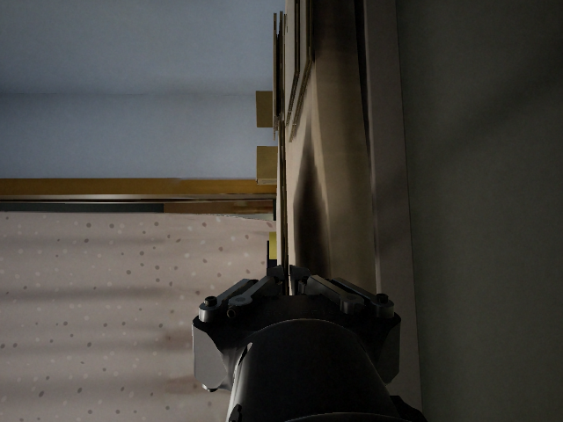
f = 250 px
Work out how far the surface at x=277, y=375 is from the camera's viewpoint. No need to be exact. around 6 cm
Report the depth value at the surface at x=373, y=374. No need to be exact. around 7 cm
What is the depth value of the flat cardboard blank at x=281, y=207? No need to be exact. around 24 cm
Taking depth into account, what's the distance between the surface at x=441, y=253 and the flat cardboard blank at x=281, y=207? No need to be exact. around 16 cm
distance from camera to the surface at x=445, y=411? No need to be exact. around 23 cm
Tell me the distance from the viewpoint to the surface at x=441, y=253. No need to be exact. around 25 cm
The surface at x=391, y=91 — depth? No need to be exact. around 25 cm
